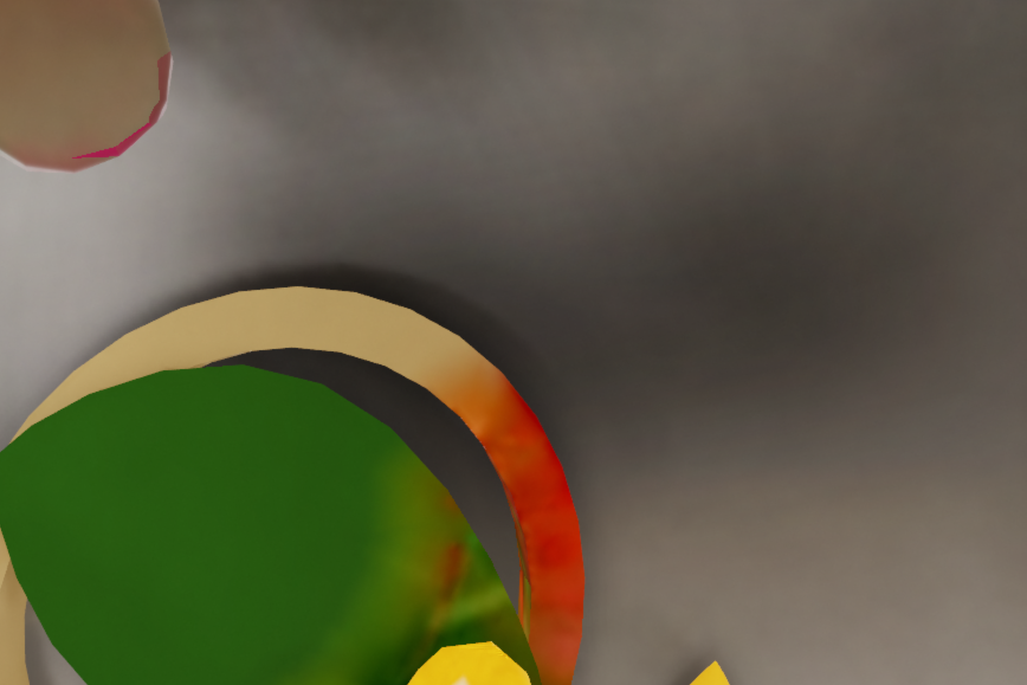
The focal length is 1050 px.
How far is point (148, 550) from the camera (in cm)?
13.0
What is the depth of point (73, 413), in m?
0.13
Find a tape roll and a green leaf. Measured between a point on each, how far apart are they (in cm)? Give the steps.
Tape roll: at (556, 551), depth ≈ 13.4 cm
Green leaf: at (179, 536), depth ≈ 13.0 cm
Difference across the image ≈ 4.8 cm
Depth difference = 13.4 - 13.0 = 0.4 cm
Total distance = √(difference across the image² + depth difference²) = √(4.8² + 0.4²) = 4.8 cm
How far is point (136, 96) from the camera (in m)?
0.07
